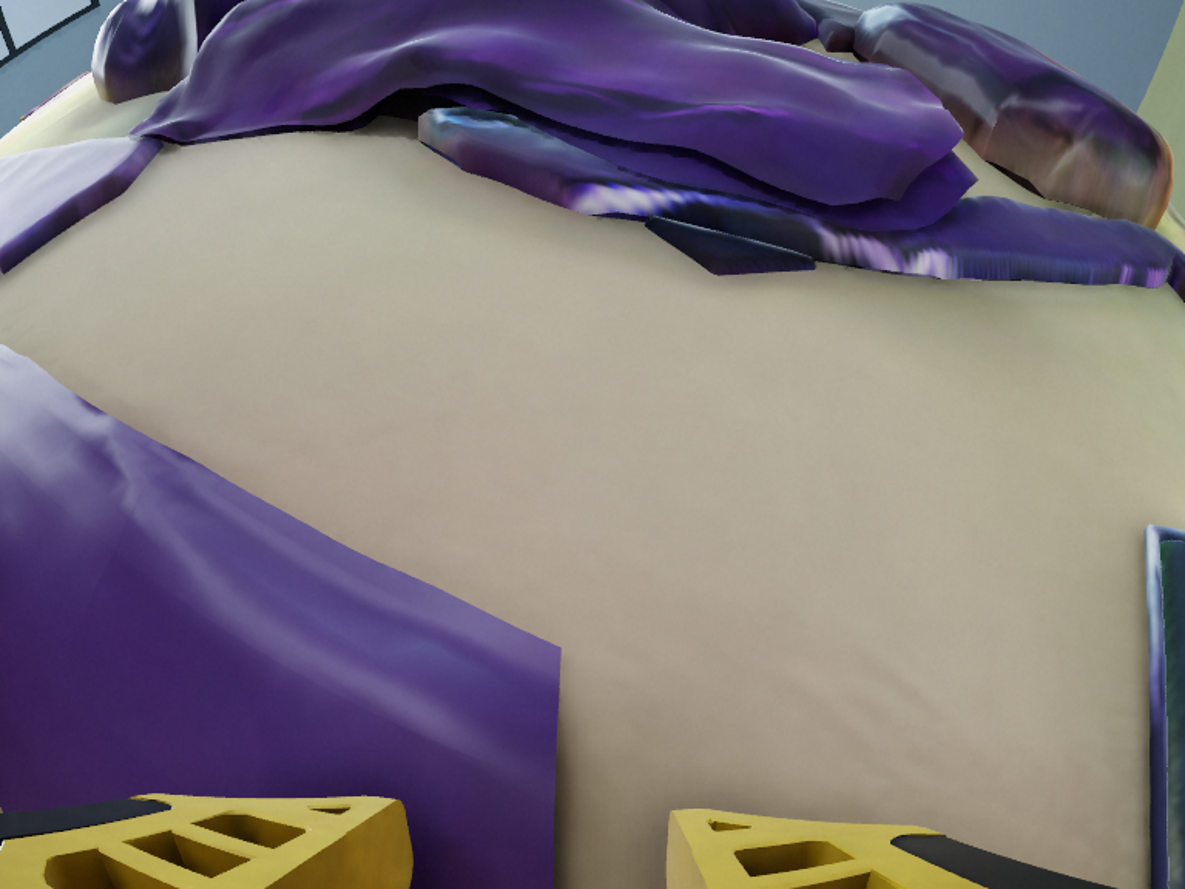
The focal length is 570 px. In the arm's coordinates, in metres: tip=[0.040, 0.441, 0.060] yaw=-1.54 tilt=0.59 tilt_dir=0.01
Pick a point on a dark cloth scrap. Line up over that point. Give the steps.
Dark cloth scrap: at (710, 246)
Where the gripper would land: (539, 829)
Offset right in the image ≈ 0.043 m
Offset up in the image ≈ 0.142 m
Image right, in the arm's axes = (cos(yaw), sin(yaw)) = (cos(-1.54), sin(-1.54)) = (0.031, -1.000)
Image up, in the arm's axes = (-sin(yaw), cos(yaw)) = (1.000, 0.031)
Move = offset right * image right + offset up * image up = 0.043 * (0.031, -1.000) + 0.142 * (1.000, 0.031) = (0.143, -0.039) m
Target = tip + move = (0.040, 0.441) + (0.143, -0.039) = (0.183, 0.402) m
Length of the move = sqrt(0.143^2 + (-0.039)^2) = 0.148 m
Lined up already (within 0.02 m)? 0.148 >= 0.02, so no
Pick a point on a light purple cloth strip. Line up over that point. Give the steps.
Light purple cloth strip: at (43, 206)
Where the gripper would land: (539, 829)
Offset right in the image ≈ -0.294 m
Offset up in the image ≈ 0.224 m
Image right, in the arm's axes = (cos(yaw), sin(yaw)) = (cos(-1.54), sin(-1.54)) = (0.031, -1.000)
Image up, in the arm's axes = (-sin(yaw), cos(yaw)) = (1.000, 0.031)
Move = offset right * image right + offset up * image up = -0.294 * (0.031, -1.000) + 0.224 * (1.000, 0.031) = (0.215, 0.301) m
Target = tip + move = (0.040, 0.441) + (0.215, 0.301) = (0.255, 0.742) m
Length of the move = sqrt(0.215^2 + 0.301^2) = 0.370 m
Lined up already (within 0.02 m)? 0.370 >= 0.02, so no
